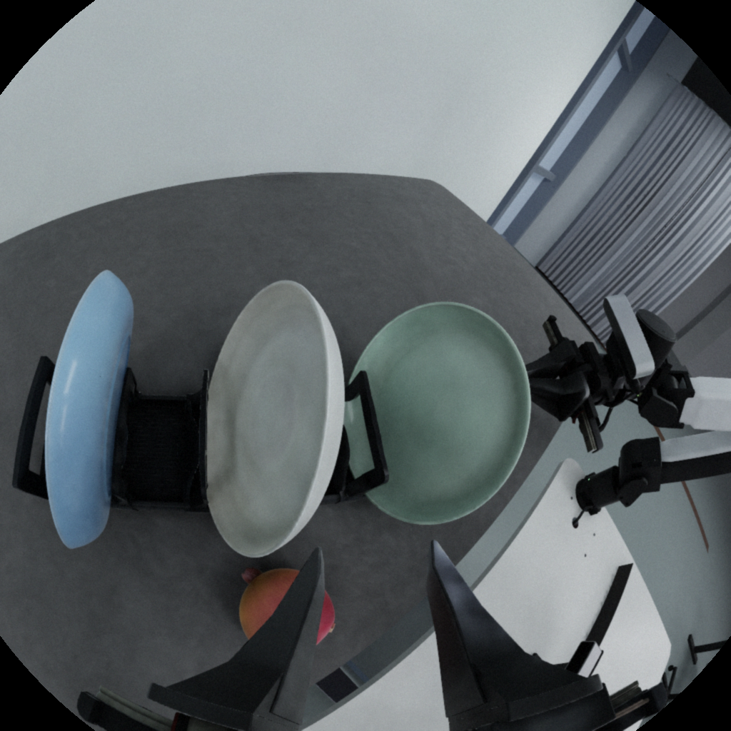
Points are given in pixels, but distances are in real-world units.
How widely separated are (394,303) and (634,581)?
2.186ft

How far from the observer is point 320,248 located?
502 mm

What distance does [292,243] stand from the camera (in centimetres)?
48.3

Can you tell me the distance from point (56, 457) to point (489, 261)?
2.721 ft

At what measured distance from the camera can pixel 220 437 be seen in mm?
272

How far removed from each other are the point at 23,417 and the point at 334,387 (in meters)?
0.268

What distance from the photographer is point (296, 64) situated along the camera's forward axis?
0.395 metres

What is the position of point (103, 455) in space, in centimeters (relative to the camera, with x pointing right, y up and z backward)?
(-14.5, -5.0, -12.6)

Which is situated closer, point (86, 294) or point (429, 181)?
point (86, 294)

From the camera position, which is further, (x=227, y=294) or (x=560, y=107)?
(x=560, y=107)

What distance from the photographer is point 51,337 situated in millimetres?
249

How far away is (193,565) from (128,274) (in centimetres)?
37.7

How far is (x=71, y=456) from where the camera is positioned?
93 mm

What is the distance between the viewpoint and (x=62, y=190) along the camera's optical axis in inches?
12.01

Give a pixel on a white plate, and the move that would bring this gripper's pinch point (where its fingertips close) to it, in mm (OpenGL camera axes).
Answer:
(268,418), offset (-78, 35, -117)

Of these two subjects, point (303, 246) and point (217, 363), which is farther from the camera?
point (303, 246)

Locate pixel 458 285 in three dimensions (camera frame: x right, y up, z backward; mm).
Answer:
(185, 160, -590)

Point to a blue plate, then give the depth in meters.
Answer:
[77,486], 0.096 meters

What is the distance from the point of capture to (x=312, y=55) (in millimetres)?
389

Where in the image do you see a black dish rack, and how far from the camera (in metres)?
[169, 445], 0.253 metres
